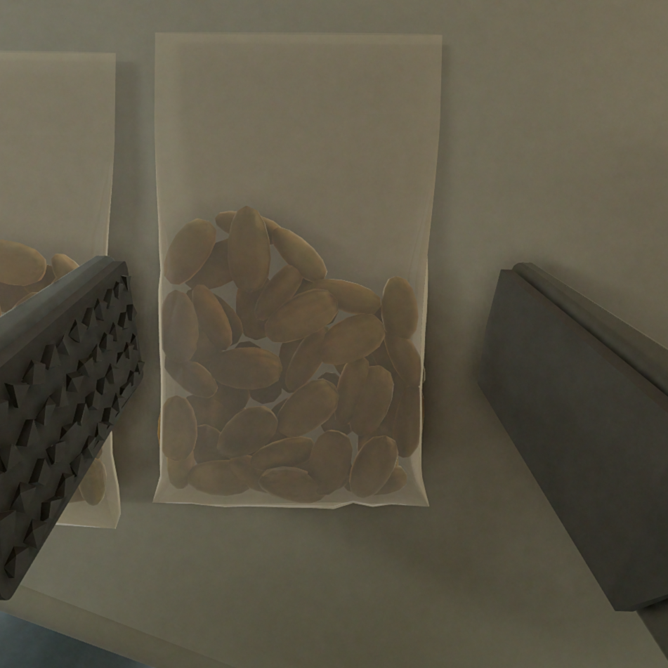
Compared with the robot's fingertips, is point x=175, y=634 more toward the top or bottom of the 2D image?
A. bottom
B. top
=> A
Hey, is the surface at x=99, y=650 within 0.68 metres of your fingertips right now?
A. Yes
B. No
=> A
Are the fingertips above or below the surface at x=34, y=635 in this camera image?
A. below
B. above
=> B
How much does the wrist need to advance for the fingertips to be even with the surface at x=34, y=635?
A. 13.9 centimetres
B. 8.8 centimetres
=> A
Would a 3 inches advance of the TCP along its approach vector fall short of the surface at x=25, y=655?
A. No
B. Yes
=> B
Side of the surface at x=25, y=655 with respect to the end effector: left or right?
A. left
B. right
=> A
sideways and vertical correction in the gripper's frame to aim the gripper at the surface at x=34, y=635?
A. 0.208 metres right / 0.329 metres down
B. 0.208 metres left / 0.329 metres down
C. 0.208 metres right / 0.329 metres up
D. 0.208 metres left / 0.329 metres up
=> B
